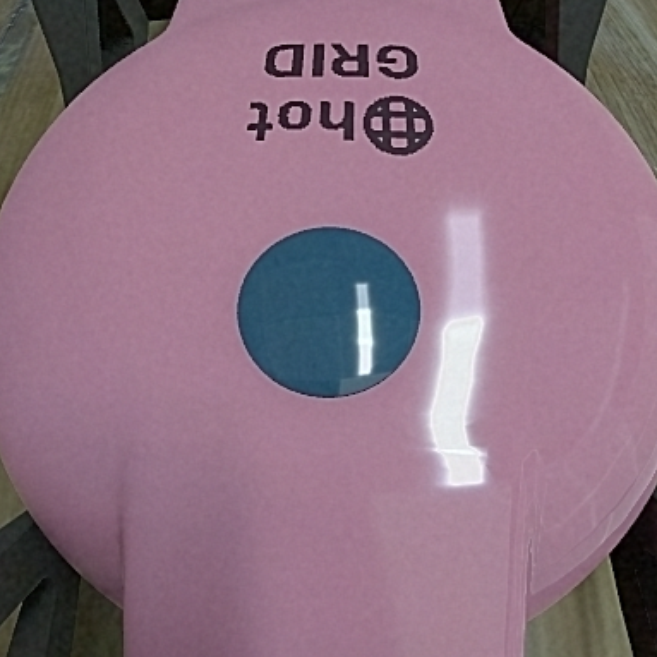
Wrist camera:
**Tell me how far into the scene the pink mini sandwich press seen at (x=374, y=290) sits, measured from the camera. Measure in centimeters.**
about 7.5 centimeters

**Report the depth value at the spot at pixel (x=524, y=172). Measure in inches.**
about 3.3 inches

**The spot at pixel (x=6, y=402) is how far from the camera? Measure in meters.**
about 0.081 meters

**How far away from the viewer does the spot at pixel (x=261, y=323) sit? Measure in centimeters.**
about 7.4 centimeters

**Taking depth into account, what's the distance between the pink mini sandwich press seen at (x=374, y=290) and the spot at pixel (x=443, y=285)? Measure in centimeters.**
about 0.9 centimeters

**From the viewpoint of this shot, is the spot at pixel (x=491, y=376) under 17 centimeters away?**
yep

